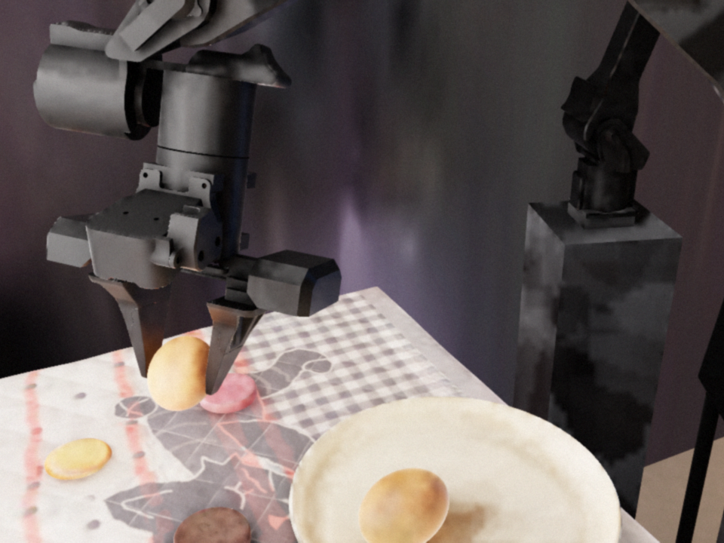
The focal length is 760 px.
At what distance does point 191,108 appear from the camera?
0.444 meters

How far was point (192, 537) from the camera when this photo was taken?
0.448 m

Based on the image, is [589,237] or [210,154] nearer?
[210,154]

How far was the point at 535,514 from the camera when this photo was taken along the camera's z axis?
18.35 inches

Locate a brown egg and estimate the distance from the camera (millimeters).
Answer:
(182, 378), 482 millimeters

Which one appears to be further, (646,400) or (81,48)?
(646,400)

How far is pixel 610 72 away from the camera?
83.5 cm

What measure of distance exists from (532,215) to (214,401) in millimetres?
541

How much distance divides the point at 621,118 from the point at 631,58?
0.064 meters

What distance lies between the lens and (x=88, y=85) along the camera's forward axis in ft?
1.489

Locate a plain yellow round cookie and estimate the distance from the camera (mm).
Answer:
(75,462), 515 mm

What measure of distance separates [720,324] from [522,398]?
302 mm

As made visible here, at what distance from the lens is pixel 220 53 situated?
454 millimetres

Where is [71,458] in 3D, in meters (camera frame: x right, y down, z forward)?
(-0.199, 0.128, 0.518)

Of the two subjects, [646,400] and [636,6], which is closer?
[636,6]

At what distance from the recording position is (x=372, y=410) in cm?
53.2

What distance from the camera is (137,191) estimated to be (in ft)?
1.506

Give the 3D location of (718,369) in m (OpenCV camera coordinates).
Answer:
(0.517, 0.142, 1.095)

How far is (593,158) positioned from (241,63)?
556 millimetres
